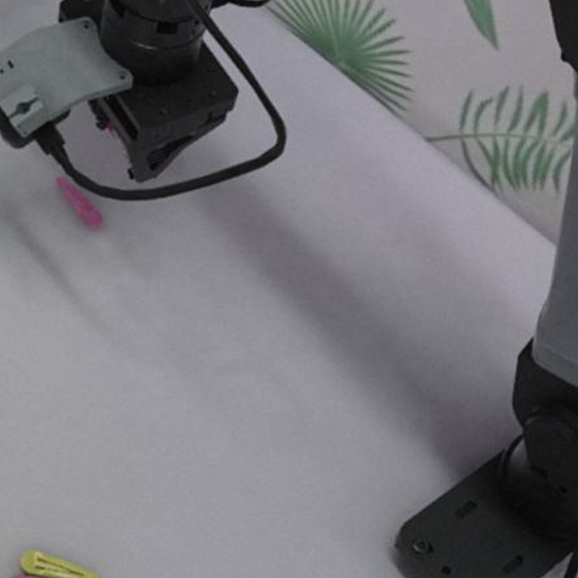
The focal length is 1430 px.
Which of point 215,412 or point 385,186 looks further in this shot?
point 385,186

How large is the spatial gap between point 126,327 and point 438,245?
222 millimetres

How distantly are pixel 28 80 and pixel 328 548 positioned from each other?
31.5cm

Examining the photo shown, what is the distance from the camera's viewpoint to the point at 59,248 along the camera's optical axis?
0.894 meters

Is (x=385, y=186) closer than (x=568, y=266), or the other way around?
(x=568, y=266)

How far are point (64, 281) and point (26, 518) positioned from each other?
157 mm

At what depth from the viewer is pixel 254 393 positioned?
34.25 inches

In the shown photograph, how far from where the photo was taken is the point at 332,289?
0.921m

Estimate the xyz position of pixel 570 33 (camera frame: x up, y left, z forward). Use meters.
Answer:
(0.100, -0.110, 0.559)

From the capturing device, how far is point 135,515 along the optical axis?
81.3 centimetres

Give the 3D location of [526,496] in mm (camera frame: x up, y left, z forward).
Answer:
(-117, -134, 817)

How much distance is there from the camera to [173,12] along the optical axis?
74.9cm

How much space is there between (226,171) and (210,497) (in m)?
0.197

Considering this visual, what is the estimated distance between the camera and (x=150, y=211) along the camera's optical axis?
0.923 meters

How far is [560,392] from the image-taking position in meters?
0.733

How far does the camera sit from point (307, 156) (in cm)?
97.3

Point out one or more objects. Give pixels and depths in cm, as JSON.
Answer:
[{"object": "pink hair clip", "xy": [77, 203], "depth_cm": 90.8}]

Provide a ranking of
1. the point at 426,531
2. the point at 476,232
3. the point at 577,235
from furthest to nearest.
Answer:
1. the point at 476,232
2. the point at 426,531
3. the point at 577,235
